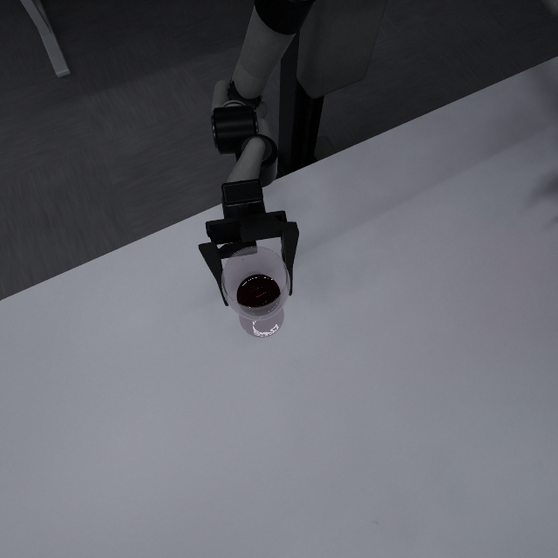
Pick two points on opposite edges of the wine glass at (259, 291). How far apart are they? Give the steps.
True size ≈ 7.5 cm
Endpoints: (222, 291), (289, 291)
Size in the image = 289 − 222 = 67 px
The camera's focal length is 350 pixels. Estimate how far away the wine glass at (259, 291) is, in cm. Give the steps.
Depth = focal length × true size / size in the image = 350 × 7.5 / 67 = 39.2 cm
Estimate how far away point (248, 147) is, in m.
0.449
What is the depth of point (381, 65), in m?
1.903
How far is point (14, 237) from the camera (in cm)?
151.4
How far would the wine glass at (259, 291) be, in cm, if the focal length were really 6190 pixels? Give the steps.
Depth = focal length × true size / size in the image = 6190 × 7.5 / 67 = 692.9 cm
